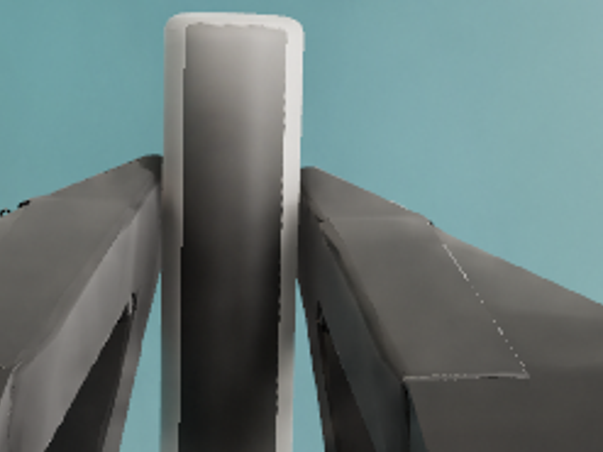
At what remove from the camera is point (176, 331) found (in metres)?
0.153

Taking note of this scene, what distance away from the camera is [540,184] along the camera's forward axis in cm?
26.1

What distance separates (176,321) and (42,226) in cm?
3.1

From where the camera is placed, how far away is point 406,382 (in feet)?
0.306

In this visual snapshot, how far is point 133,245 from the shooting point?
5.47 inches

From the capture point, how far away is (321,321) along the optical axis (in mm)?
147

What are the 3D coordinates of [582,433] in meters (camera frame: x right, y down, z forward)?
(0.019, 0.014, 0.089)

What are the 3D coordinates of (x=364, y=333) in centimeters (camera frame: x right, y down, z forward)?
(0.5, 0.9, 10.8)

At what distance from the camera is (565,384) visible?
0.307 feet

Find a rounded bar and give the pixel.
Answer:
(218, 252)

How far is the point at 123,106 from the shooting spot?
0.836ft

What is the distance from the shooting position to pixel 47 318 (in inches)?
3.99

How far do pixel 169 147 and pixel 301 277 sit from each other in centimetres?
2.3
